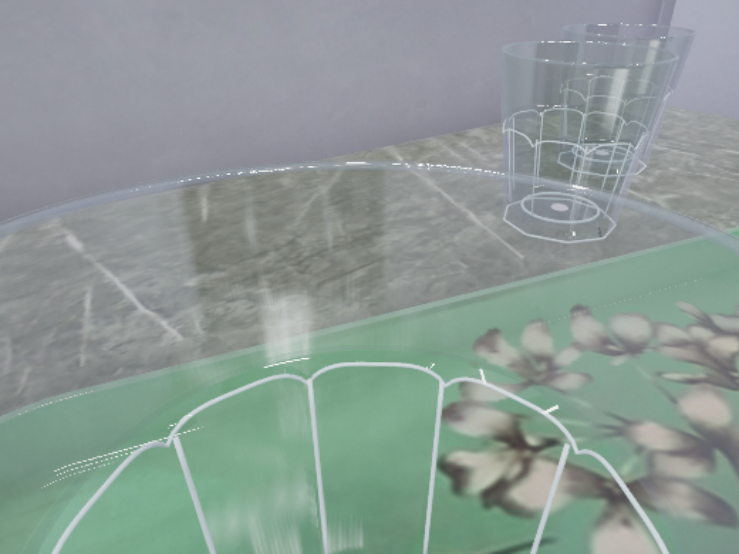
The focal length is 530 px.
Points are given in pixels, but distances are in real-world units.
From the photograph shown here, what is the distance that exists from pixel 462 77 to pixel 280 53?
0.166 meters

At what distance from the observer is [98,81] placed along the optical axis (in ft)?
1.013

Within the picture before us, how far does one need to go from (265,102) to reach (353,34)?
0.266ft

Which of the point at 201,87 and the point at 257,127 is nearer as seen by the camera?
the point at 201,87

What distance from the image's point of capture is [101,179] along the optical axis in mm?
331

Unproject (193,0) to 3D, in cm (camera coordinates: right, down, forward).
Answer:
(-10.2, -16.2, 31.7)

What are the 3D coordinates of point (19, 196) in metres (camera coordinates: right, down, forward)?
(-0.199, -0.046, 0.312)

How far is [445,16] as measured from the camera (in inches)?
16.22

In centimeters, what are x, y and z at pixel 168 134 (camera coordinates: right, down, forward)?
(-12.6, -9.0, 34.0)

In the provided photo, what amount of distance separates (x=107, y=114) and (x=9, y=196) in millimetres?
71

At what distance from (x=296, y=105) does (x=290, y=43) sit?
0.133 ft

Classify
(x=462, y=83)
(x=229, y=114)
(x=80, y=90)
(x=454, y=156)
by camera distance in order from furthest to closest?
(x=462, y=83) → (x=454, y=156) → (x=229, y=114) → (x=80, y=90)

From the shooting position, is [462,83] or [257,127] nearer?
[257,127]

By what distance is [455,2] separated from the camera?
1.350 ft

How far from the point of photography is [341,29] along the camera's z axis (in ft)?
1.219

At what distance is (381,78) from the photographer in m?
0.405

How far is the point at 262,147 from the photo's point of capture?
0.376m

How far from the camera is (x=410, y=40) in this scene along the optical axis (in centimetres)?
40.4

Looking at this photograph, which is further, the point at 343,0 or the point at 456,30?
the point at 456,30

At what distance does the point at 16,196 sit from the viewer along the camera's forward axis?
0.311 m

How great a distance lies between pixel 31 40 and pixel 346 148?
0.204 meters

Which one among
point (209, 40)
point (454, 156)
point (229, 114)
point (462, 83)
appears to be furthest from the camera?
point (462, 83)

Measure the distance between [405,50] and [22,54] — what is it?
9.74 inches
